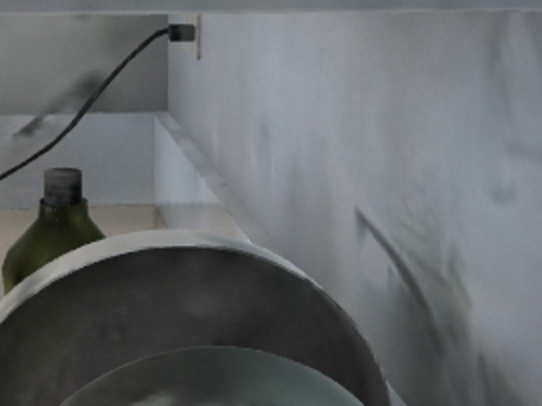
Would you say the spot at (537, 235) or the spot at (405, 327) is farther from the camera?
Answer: As for the spot at (537, 235) and the spot at (405, 327), the farther away is the spot at (405, 327).
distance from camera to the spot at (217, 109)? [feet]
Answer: The spot at (217, 109) sits 5.2 ft from the camera.
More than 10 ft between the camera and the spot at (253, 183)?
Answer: No
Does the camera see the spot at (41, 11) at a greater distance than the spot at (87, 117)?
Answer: No
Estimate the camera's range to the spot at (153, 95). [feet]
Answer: The distance between the camera and the spot at (153, 95) comes out to 6.6 ft.
